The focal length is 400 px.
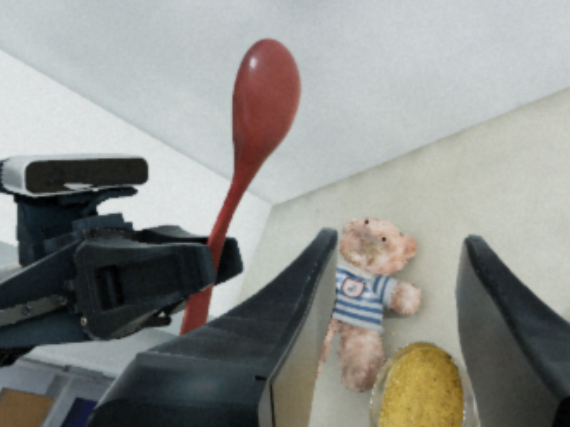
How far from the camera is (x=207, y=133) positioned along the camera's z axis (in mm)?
995

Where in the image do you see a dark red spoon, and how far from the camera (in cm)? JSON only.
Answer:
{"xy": [257, 123], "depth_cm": 18.8}

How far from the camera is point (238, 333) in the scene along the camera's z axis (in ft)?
0.248

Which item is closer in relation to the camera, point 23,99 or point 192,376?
point 192,376

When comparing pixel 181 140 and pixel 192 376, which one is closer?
pixel 192 376

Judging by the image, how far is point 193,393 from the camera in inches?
2.31

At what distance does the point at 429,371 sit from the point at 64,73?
3.053ft

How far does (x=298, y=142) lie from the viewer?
0.907 meters

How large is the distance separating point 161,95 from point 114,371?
135.4 centimetres

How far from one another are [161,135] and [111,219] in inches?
32.76

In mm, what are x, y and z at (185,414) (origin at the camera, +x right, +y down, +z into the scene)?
(-11, 25, 59)

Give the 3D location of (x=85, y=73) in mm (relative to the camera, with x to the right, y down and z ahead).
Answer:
(-391, -301, 941)

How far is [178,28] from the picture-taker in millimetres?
726

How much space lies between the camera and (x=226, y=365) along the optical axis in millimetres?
64

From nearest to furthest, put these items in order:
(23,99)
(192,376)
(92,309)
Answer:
(192,376) < (92,309) < (23,99)

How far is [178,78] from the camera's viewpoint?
0.848 meters

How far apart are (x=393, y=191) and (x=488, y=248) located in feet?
2.355

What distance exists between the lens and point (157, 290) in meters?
0.242
